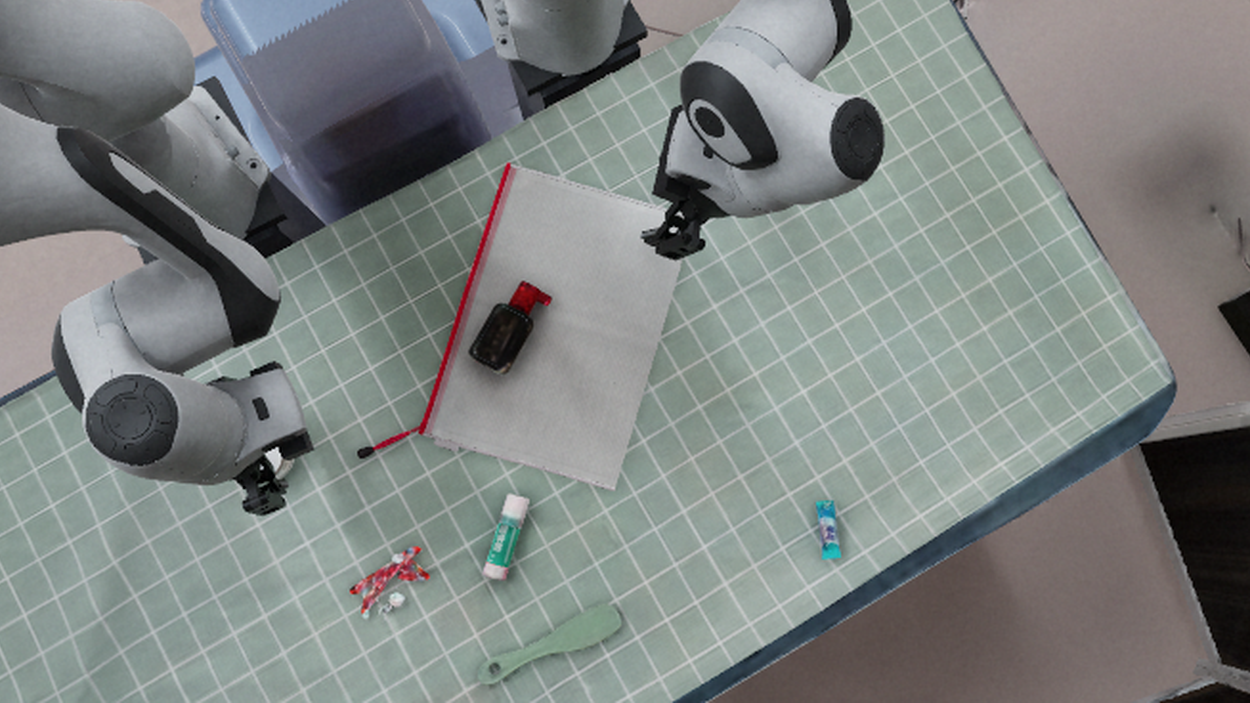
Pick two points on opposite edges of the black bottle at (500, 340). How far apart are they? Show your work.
Physical size ≈ 7.7 cm
Opposite edges: (485, 367), (518, 309)
Size in the image = sqrt((518 - 485)^2 + (367 - 309)^2) = 67 px
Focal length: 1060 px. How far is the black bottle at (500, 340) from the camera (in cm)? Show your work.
Distance = focal length * physical size / size in the image = 1060 * 7.7 / 67 = 121.8 cm
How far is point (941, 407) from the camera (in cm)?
124.6
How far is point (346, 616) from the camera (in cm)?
119.1
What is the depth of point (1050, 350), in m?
1.262
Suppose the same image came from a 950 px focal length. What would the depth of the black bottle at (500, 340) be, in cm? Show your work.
Distance = focal length * physical size / size in the image = 950 * 7.7 / 67 = 109.2 cm
